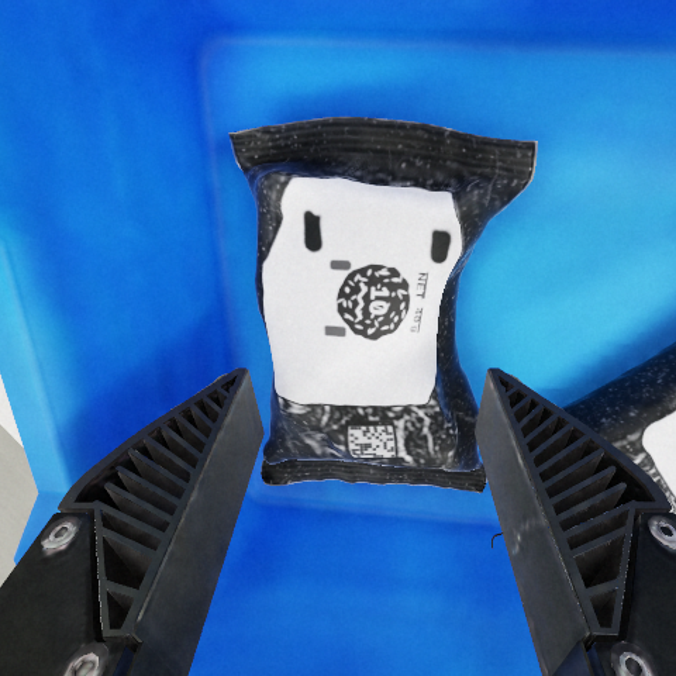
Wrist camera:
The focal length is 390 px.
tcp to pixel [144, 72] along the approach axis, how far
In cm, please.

Close to 4.1 cm.

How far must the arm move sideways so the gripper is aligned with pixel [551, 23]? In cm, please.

Probably 5.2 cm right.

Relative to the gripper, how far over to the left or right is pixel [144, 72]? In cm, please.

Probably 6.2 cm left.

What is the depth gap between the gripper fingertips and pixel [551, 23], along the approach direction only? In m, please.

Around 0.055 m to go.

